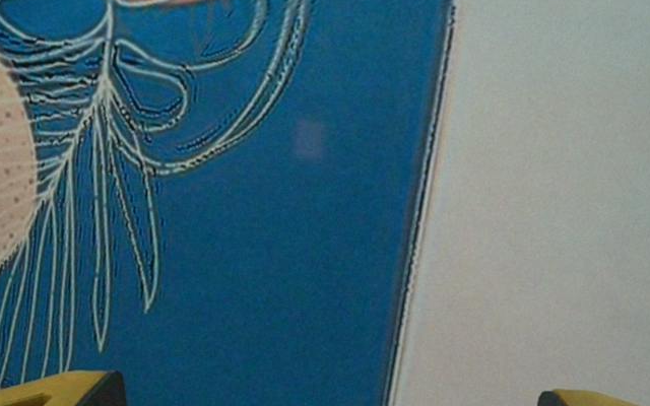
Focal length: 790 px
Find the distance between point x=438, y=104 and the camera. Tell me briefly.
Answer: About 34.0 centimeters.
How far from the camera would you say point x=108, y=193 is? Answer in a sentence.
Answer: Its depth is about 41.6 centimeters.
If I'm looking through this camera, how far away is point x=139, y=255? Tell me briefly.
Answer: 41.1 centimeters, roughly.
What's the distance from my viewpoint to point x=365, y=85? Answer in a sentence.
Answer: The camera is 35.2 centimeters from point x=365, y=85.
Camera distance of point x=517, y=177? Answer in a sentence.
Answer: The camera is 32.9 centimeters from point x=517, y=177.
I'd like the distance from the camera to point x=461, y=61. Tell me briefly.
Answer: Roughly 33.4 centimeters from the viewpoint.
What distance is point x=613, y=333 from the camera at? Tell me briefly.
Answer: Depth: 32.0 centimeters.
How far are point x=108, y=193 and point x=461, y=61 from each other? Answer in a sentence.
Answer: I'd say 19.9 centimeters.
